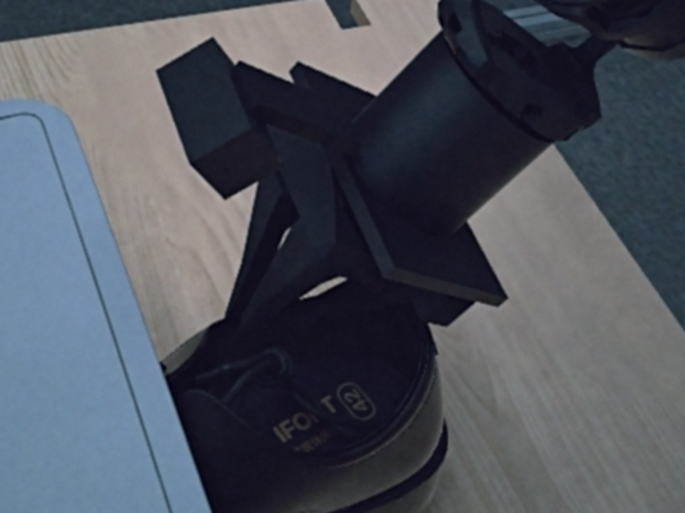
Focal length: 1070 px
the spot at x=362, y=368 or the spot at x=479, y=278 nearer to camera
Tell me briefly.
Should be the spot at x=479, y=278.
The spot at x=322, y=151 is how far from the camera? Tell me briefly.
Looks like 39 centimeters.
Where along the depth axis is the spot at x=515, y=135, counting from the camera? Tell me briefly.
Looks like 36 centimeters.
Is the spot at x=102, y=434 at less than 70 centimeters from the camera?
yes
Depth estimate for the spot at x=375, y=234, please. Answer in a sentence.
It's 36 centimeters away.
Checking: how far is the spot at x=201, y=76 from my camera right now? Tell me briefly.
Maybe 34 centimeters.
